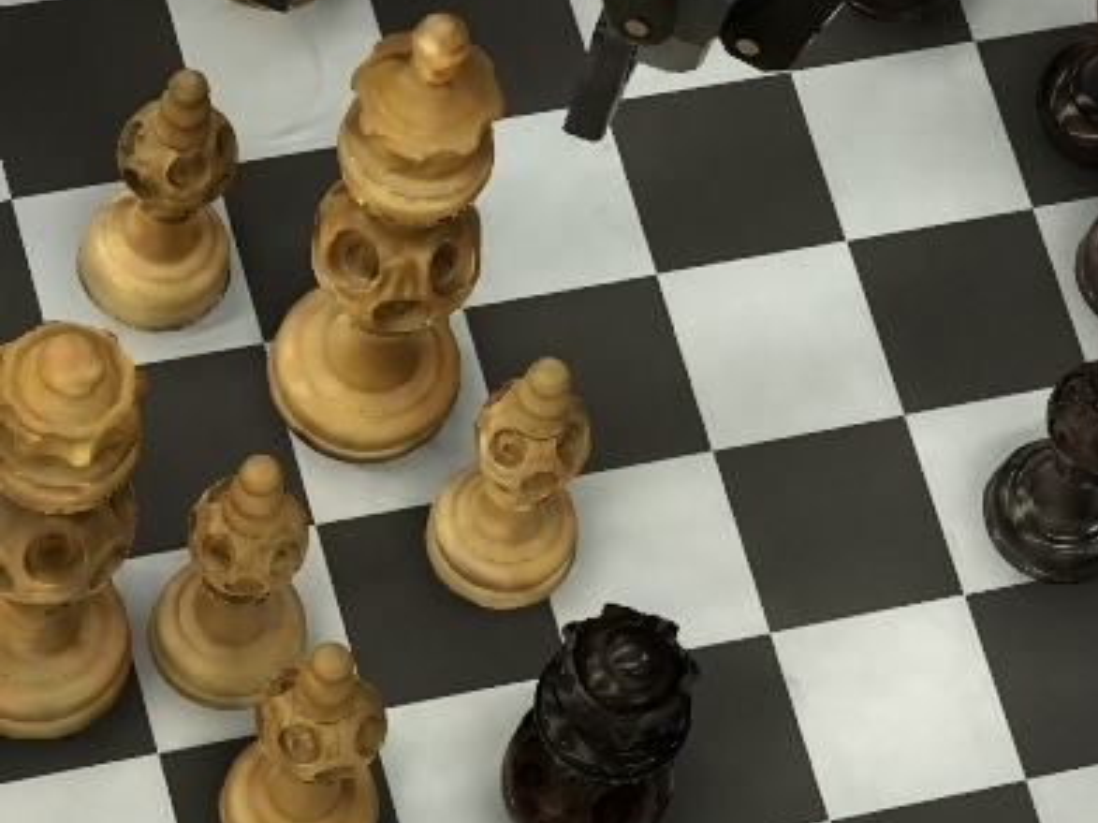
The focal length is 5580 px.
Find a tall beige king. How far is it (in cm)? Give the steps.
Position in the image: (411, 164)
Opposite edges: (314, 213), (480, 263)
Apparent size = √((480 - 314)² + (263 - 213)²) = 173 px
Actual size ≈ 3.1 cm
Distance = focal length · actual size / apparent size = 5580 · 3.1 / 173 = 100.0 cm
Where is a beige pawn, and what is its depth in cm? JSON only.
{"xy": [167, 206], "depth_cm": 102.3}
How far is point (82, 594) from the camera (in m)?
0.98
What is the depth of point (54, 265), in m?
1.06
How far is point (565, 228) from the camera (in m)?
1.09
